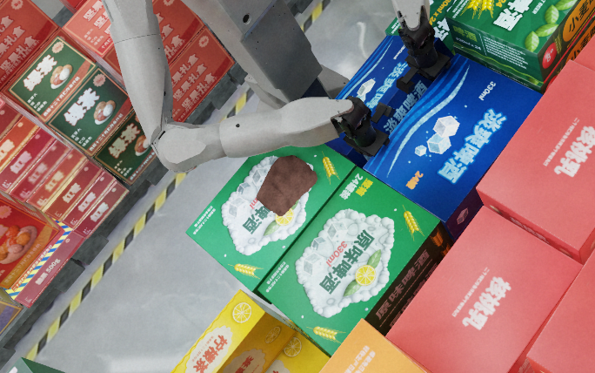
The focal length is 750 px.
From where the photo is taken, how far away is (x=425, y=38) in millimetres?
1804

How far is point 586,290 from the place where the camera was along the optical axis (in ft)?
4.458

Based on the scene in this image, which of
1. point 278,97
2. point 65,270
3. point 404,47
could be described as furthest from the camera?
point 65,270

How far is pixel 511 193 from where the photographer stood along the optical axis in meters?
1.533

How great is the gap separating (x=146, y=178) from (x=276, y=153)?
1.601 meters

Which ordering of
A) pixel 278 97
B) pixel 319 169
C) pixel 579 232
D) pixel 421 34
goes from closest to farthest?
1. pixel 579 232
2. pixel 421 34
3. pixel 319 169
4. pixel 278 97

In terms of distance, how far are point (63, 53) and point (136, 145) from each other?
1.633 ft

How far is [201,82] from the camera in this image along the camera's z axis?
338.6cm

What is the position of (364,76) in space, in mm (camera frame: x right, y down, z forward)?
(194, -317, 2127)

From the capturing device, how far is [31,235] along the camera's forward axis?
3.199 metres

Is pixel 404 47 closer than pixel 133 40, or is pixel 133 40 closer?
pixel 133 40

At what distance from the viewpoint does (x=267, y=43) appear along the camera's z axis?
86.06 inches

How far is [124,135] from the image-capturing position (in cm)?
321.1

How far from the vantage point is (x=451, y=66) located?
1.919m

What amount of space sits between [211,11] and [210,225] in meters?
0.578

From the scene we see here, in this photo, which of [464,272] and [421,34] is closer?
[464,272]

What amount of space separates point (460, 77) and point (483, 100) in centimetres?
9.8

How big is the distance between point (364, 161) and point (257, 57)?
1.612 feet

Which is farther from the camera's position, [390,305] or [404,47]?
[404,47]

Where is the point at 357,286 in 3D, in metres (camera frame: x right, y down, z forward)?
(0.143, 0.234, 1.755)

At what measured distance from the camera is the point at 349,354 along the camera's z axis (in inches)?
54.47

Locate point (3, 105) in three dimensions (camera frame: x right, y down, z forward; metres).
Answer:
(-1.064, -0.292, 2.748)

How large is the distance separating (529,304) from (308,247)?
59.1 centimetres
